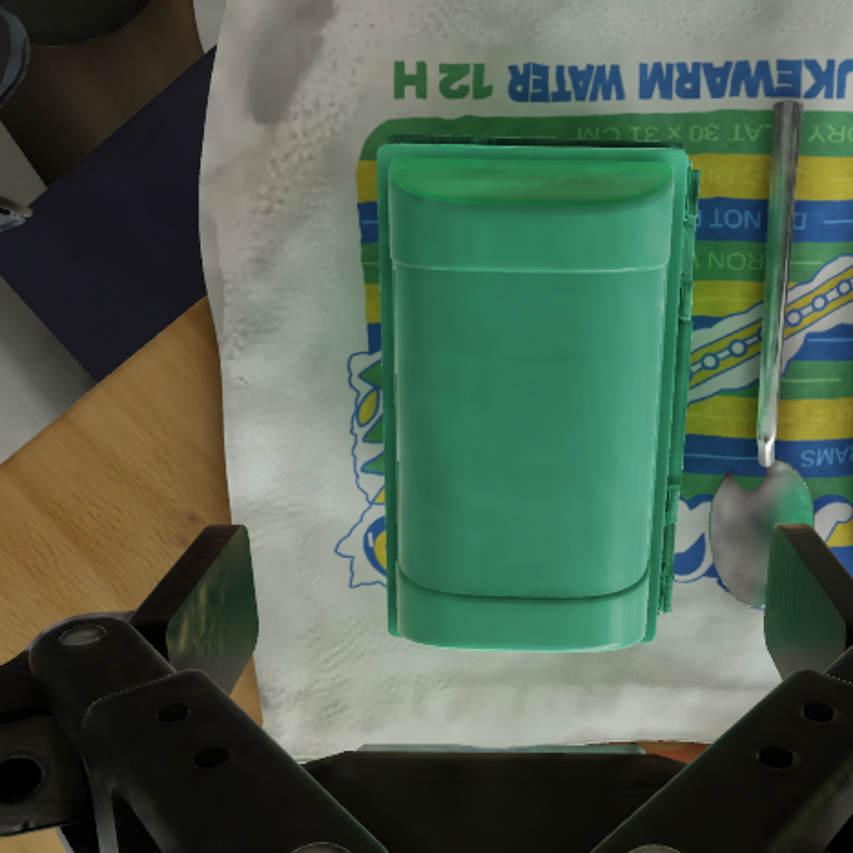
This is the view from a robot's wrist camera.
### How would you describe where the green storage box at (545, 431) is, relative to the fingers, on all three gripper axes (centimeters)?
0.7 centimeters to the right, 0.3 centimeters up, 6.2 centimeters forward

### How would you describe where the metal spoon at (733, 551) is, relative to the fingers, on all three gripper axes?
(A) 7.4 centimeters to the right, 6.5 centimeters down, 14.9 centimeters forward (B) 7.4 centimeters to the left, 6.5 centimeters up, 14.9 centimeters forward (C) 7.4 centimeters to the right, 6.5 centimeters up, 14.9 centimeters forward (D) 7.4 centimeters to the left, 6.5 centimeters down, 14.9 centimeters forward
A

### How would you describe where the surface at (325, 726) is, relative to the fingers, on all three gripper axes?
(A) 6.9 centimeters to the right, 13.0 centimeters down, 14.3 centimeters forward (B) 6.9 centimeters to the left, 13.0 centimeters down, 14.3 centimeters forward (C) 6.9 centimeters to the left, 13.0 centimeters up, 14.3 centimeters forward (D) 6.9 centimeters to the right, 13.0 centimeters up, 14.3 centimeters forward
B

